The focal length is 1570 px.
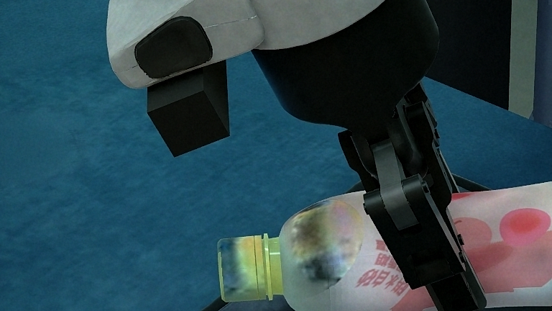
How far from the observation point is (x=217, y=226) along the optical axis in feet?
2.81

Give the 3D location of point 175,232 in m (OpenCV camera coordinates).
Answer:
(-0.055, 0.042, 0.855)

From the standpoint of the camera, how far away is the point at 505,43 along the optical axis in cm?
123.0

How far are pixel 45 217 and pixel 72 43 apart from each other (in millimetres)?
178

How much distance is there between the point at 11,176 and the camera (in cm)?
90.6

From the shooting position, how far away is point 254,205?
2.852ft

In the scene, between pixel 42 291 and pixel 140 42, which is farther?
pixel 42 291

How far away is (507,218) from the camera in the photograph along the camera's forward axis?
2.354ft

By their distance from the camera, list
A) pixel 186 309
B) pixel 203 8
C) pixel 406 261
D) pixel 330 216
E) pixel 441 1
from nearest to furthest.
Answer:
pixel 203 8
pixel 406 261
pixel 330 216
pixel 186 309
pixel 441 1

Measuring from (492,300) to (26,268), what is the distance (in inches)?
10.22

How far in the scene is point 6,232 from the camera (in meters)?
0.86

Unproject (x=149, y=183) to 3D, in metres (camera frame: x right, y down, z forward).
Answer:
(-0.072, 0.016, 0.891)

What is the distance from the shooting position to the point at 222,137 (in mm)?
636

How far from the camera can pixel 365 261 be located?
2.325ft

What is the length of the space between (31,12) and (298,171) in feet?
0.85

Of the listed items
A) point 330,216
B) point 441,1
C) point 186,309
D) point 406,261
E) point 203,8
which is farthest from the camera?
point 441,1

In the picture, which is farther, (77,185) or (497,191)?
(77,185)

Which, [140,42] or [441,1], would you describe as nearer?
[140,42]

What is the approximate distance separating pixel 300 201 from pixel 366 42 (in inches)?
10.11

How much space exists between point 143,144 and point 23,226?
0.308 feet

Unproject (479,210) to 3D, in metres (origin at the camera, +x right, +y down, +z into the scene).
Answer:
(0.093, 0.025, 0.721)

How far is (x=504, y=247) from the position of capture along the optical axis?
0.71 meters

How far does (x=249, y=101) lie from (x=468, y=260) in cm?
28.3
